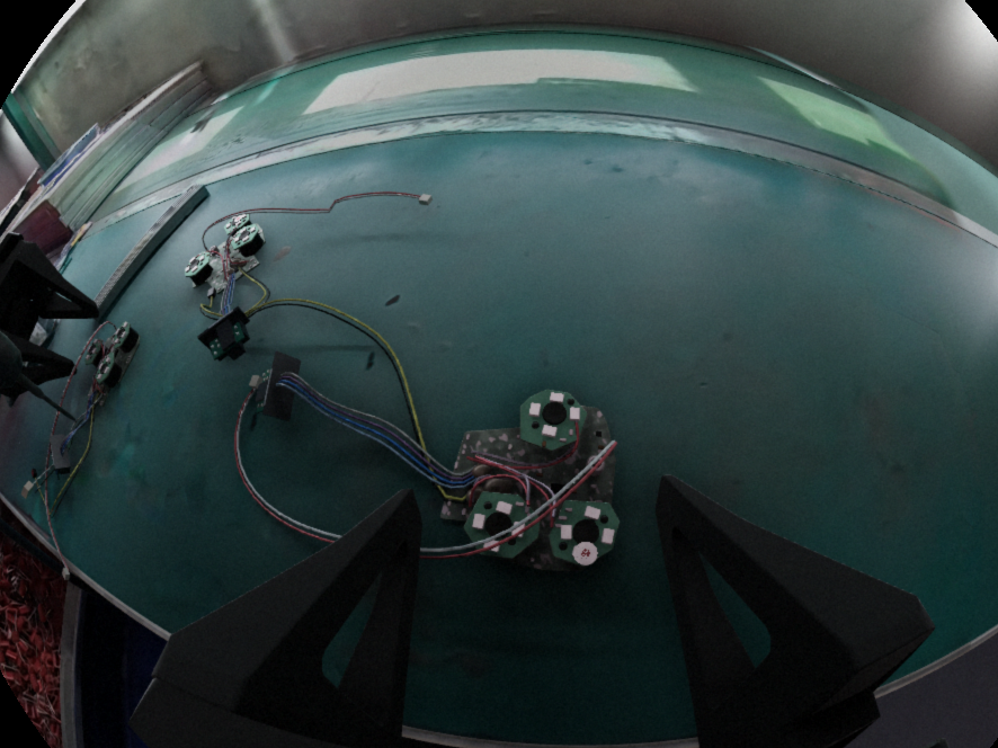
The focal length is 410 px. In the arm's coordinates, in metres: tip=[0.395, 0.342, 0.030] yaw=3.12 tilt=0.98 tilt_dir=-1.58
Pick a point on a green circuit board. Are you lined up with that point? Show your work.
Green circuit board: at (538, 455)
Going straight down, the gripper lands at: (538, 511)
Gap right in the image ≈ 0.001 m
Gap up in the image ≈ 0.019 m
Image right, in the arm's axes = (cos(yaw), sin(yaw)) = (cos(3.12), sin(3.12)) = (-1.000, 0.022)
Image up, in the arm's axes = (-sin(yaw), cos(yaw)) = (-0.022, -1.000)
Move = gap right × image right + gap up × image up = 0.001 × (-1.000, 0.022) + 0.019 × (-0.022, -1.000) = (-0.001, -0.019) m
Target = tip + move = (0.395, 0.342) + (-0.001, -0.019) = (0.394, 0.323) m
Length of the move = √((-0.001)² + (-0.019)²) = 0.019 m
Lined up (within 0.02 m)? 0.019 < 0.02, so yes
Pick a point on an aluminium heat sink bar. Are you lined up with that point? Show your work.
Aluminium heat sink bar: at (193, 197)
Going straight down, the gripper lands at: (538, 511)
Gap right in the image ≈ -0.265 m
Gap up in the image ≈ 0.232 m
Image right, in the arm's axes = (cos(yaw), sin(yaw)) = (cos(3.12), sin(3.12)) = (-1.000, 0.022)
Image up, in the arm's axes = (-sin(yaw), cos(yaw)) = (-0.022, -1.000)
Move = gap right × image right + gap up × image up = -0.265 × (-1.000, 0.022) + 0.232 × (-0.022, -1.000) = (0.260, -0.238) m
Target = tip + move = (0.395, 0.342) + (0.260, -0.238) = (0.655, 0.104) m
Length of the move = √(0.260² + (-0.238)²) = 0.352 m
Lined up (within 0.02 m)? 0.352 ≥ 0.02, so no
